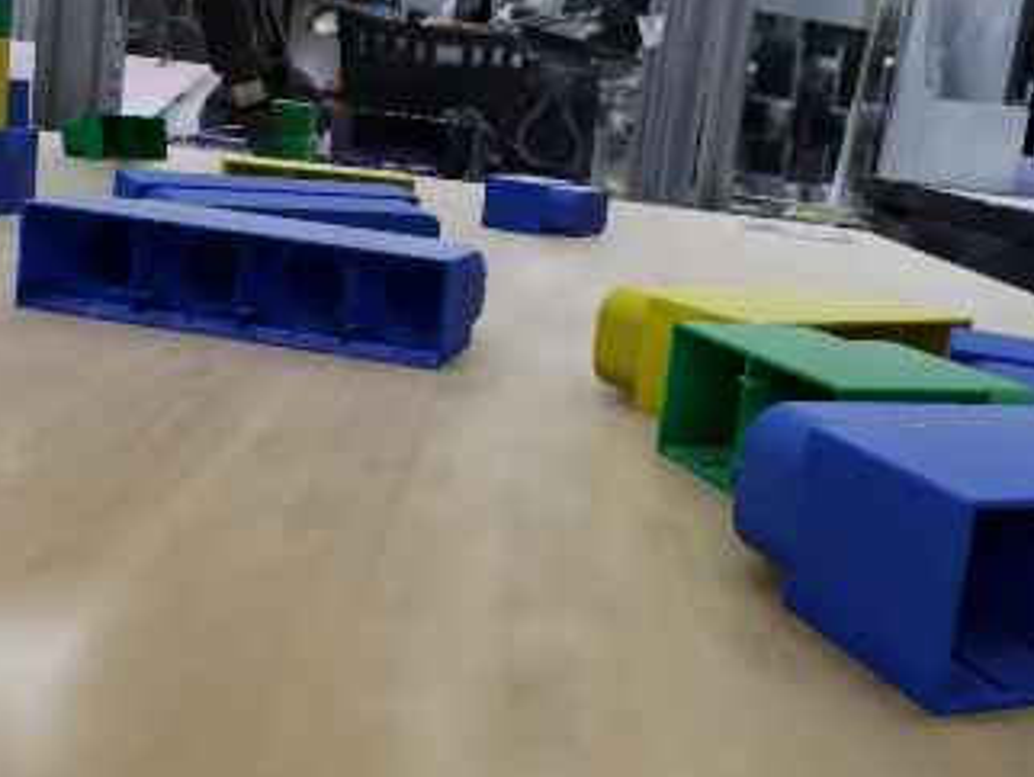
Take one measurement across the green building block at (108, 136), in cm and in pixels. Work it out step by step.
True size ≈ 7.3 cm
Endpoints: (61, 136), (166, 136)
Apparent size = 166 − 61 = 105 px
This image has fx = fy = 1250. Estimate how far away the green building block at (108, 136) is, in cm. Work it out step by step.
Depth = focal length × true size / apparent size = 1250 × 7.3 / 105 = 86.9 cm
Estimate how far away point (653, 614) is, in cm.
19.6
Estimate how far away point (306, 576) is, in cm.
19.4
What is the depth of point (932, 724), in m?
0.171
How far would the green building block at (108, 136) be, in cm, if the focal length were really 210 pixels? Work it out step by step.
Depth = focal length × true size / apparent size = 210 × 7.3 / 105 = 14.6 cm
